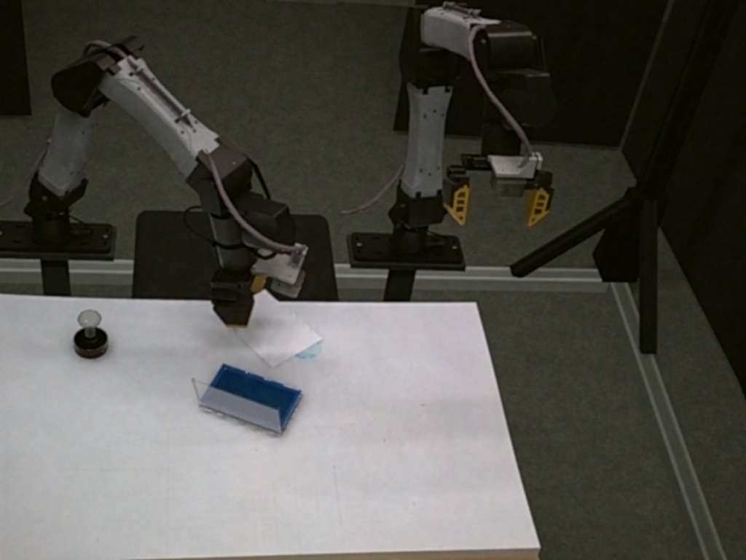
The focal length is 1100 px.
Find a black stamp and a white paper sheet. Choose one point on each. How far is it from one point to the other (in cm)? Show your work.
Black stamp: pixel (97, 343), depth ≈ 170.5 cm
White paper sheet: pixel (279, 324), depth ≈ 181.7 cm
Difference in the image plane ≈ 27.2 cm
Depth difference = 181.7 - 170.5 = 11.2 cm
Straight-line distance = √(difference in the image plane² + depth difference²) = √(27.2² + 11.2²) = 29.4 cm
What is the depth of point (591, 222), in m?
2.933
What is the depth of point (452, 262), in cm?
198.0
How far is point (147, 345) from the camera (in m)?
1.745
